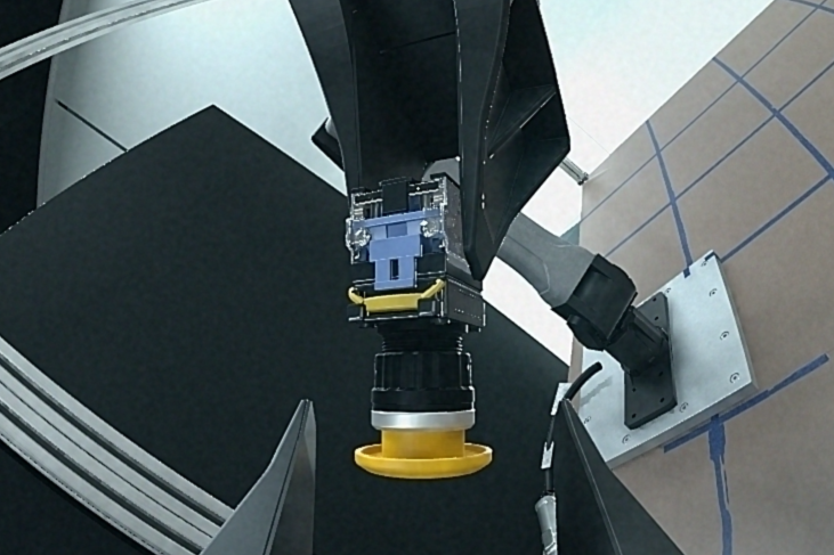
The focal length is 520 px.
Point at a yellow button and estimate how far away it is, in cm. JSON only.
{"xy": [410, 271], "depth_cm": 13.1}
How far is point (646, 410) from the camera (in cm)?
52.7
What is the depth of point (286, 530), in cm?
12.2
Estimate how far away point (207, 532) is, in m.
0.365
